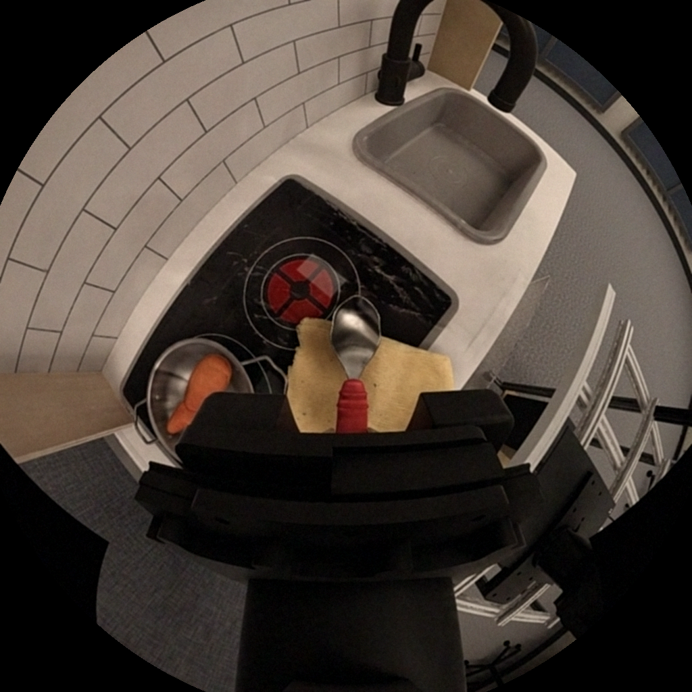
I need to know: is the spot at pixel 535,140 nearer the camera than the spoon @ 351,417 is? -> No
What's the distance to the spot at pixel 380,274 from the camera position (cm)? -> About 19.2 centimetres
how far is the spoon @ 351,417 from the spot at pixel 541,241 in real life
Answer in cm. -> About 26.0 centimetres
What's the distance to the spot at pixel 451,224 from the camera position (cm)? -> About 19.7 centimetres
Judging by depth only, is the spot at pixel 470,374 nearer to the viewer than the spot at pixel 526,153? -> Yes
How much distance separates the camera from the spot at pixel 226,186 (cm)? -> About 19.2 centimetres
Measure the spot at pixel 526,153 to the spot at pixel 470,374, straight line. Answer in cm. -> About 33.0 centimetres
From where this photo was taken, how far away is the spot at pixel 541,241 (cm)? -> About 20.1 centimetres
